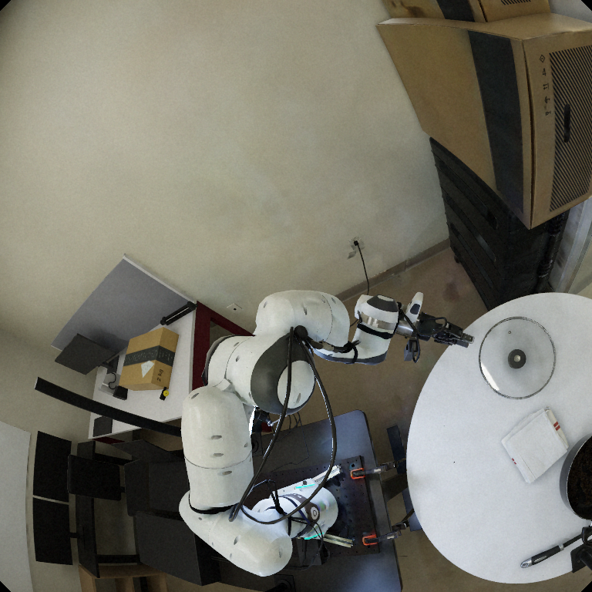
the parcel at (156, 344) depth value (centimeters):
152.4
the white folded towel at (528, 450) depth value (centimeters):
49.9
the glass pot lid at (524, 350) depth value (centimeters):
62.4
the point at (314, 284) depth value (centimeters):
183.5
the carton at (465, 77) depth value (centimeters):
47.8
